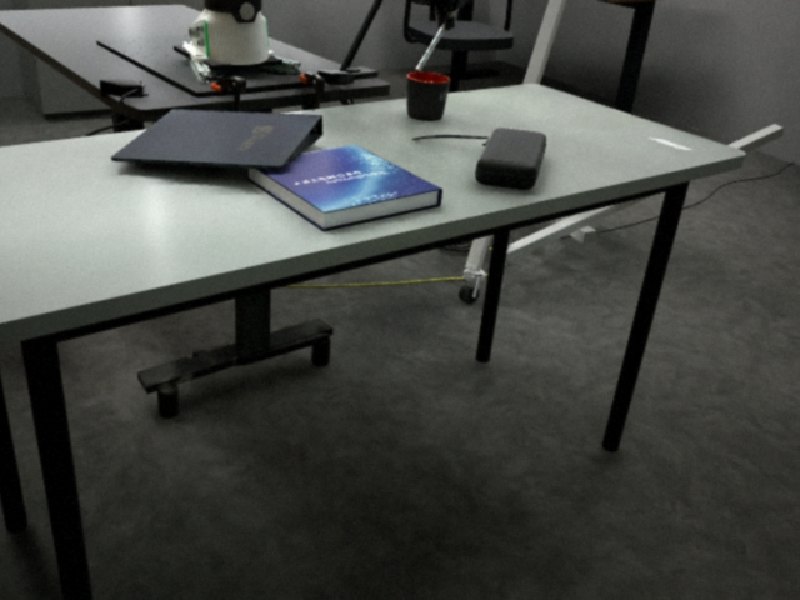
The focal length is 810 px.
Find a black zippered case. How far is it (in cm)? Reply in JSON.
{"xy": [511, 165], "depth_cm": 133.0}
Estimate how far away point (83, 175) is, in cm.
127.6
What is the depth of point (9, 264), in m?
0.999
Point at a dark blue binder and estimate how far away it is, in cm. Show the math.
Position in the image: (193, 140)
Edges: (139, 135), (313, 142)
Span in the image = sqrt((313 - 139)^2 + (142 - 135)^2) = 174 px
Real span: about 29.6 cm
Depth = focal length * real span / span in the image = 810 * 29.6 / 174 = 137.8 cm
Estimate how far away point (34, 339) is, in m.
0.951
